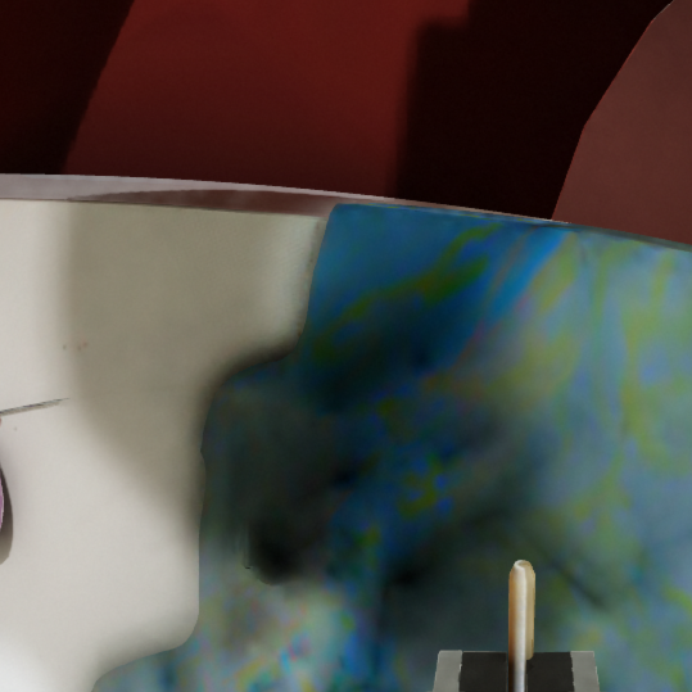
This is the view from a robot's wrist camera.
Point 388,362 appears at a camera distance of 8.9 inches.
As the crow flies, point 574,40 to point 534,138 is 3.4 inches.
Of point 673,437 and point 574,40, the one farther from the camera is point 574,40.
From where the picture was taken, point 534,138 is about 25.3 inches away.
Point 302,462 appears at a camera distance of 9.3 inches.
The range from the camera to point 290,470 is 9.4 inches.
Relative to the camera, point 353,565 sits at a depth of 9.0 inches.
